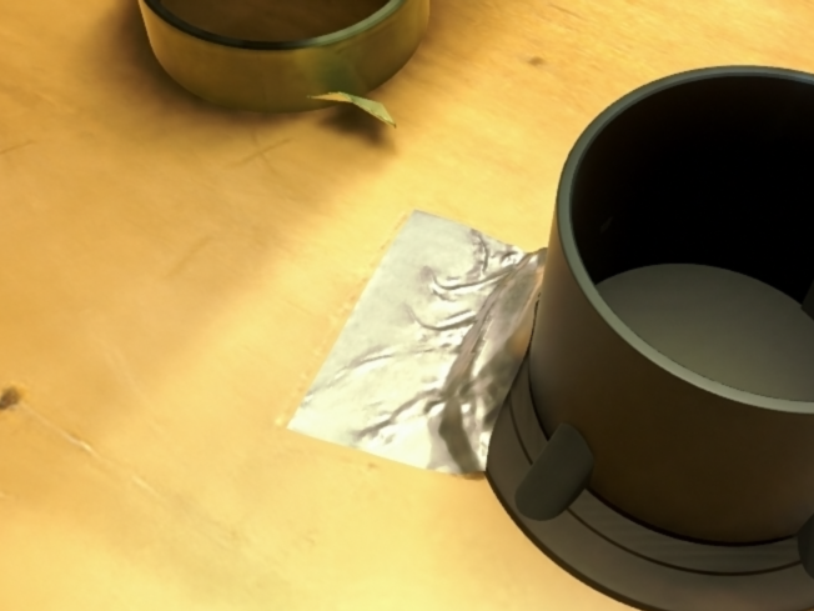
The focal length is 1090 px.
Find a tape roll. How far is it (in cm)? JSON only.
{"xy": [220, 69], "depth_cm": 28.5}
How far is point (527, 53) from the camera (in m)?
0.31
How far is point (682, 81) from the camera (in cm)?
21.3
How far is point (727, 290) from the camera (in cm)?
26.5
